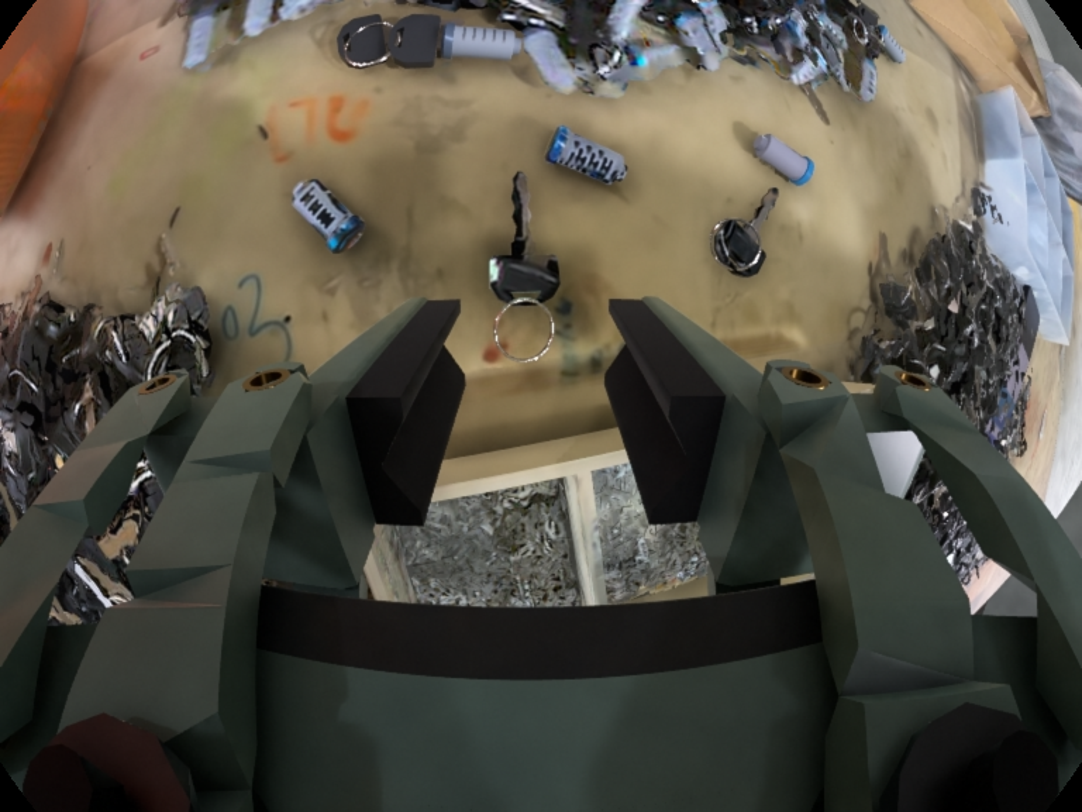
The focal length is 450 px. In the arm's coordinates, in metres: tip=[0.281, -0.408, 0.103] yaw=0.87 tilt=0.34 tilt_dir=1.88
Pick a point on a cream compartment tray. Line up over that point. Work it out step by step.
Cream compartment tray: at (576, 472)
Where the gripper would land: (498, 334)
Gap right in the picture: about 0.022 m
Gap up in the picture: about -0.046 m
Picture right, in the arm's axes = (cos(yaw), sin(yaw)) = (cos(0.87), sin(0.87)) = (0.645, 0.764)
Picture up, in the arm's axes = (-sin(yaw), cos(yaw)) = (-0.764, 0.645)
Move = gap right * picture right + gap up * picture up = 0.022 * (0.645, 0.764) + (-0.046) * (-0.764, 0.645) = (0.049, -0.013) m
New position = tip + move = (0.281, -0.408) + (0.049, -0.013) = (0.330, -0.421) m
Length of the move = sqrt(0.049^2 + (-0.013)^2) = 0.051 m
Lined up before moving (within 0.02 m)? 0.051 >= 0.02, so no
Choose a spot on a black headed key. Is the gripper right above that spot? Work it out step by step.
Black headed key: at (534, 271)
Where the gripper would land: (498, 334)
Gap right in the picture: about 0.013 m
Gap up in the picture: about 0.024 m
Picture right, in the arm's axes = (cos(yaw), sin(yaw)) = (cos(0.87), sin(0.87)) = (0.645, 0.764)
Picture up, in the arm's axes = (-sin(yaw), cos(yaw)) = (-0.764, 0.645)
Move = gap right * picture right + gap up * picture up = 0.013 * (0.645, 0.764) + 0.024 * (-0.764, 0.645) = (-0.010, 0.025) m
New position = tip + move = (0.281, -0.408) + (-0.010, 0.025) = (0.271, -0.383) m
Length of the move = sqrt((-0.010)^2 + 0.025^2) = 0.027 m
Lined up (within 0.02 m)? 0.027 >= 0.02, so no
